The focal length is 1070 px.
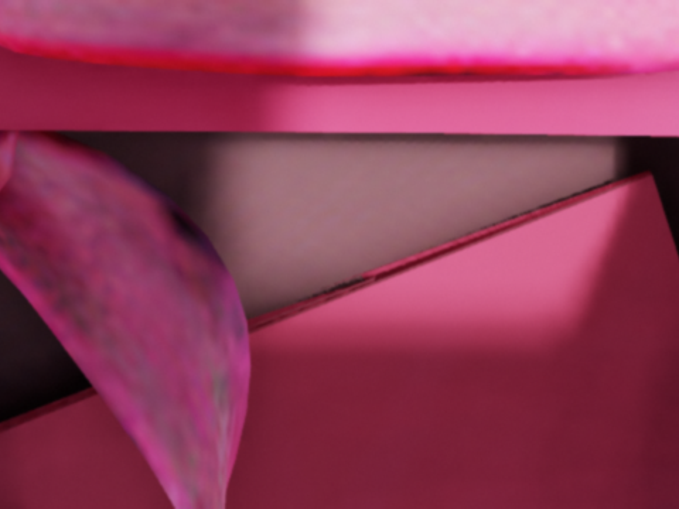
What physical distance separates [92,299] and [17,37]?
24 mm

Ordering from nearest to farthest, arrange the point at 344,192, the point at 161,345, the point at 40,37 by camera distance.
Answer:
the point at 40,37 → the point at 161,345 → the point at 344,192

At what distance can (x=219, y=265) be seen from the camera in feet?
0.285

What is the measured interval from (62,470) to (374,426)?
36 millimetres

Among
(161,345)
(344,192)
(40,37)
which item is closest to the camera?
(40,37)

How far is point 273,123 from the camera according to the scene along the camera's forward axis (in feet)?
0.243

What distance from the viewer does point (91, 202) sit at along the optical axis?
0.082m

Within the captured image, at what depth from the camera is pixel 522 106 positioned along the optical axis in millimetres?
75

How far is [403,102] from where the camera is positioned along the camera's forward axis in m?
0.074

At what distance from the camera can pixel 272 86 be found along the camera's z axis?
2.90 inches

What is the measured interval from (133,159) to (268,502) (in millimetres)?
44

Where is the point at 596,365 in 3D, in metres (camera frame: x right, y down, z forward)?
(0.029, 0.013, 0.122)

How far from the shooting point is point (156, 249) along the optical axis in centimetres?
8.4

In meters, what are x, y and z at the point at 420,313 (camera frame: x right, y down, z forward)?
(0.009, 0.006, 0.118)

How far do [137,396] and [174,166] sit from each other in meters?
0.038

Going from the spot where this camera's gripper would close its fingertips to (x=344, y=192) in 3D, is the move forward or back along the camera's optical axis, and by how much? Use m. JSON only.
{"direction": "forward", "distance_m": 0.025}

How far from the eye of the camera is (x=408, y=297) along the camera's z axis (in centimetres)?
11.8

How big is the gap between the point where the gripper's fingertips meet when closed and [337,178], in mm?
26

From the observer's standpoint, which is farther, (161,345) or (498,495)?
(498,495)

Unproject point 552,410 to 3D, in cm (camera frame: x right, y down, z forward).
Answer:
(2.5, 1.8, 12.4)

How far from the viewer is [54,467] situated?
0.124 m

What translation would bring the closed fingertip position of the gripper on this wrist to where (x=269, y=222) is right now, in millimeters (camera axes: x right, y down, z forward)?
(-4, -4, 26)

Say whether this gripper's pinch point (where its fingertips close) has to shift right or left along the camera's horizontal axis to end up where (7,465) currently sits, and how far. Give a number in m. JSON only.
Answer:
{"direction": "left", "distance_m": 0.034}

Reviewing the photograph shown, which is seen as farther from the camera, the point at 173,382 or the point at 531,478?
the point at 531,478

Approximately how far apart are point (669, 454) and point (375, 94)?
0.074 metres

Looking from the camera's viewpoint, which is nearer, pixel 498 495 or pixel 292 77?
pixel 292 77
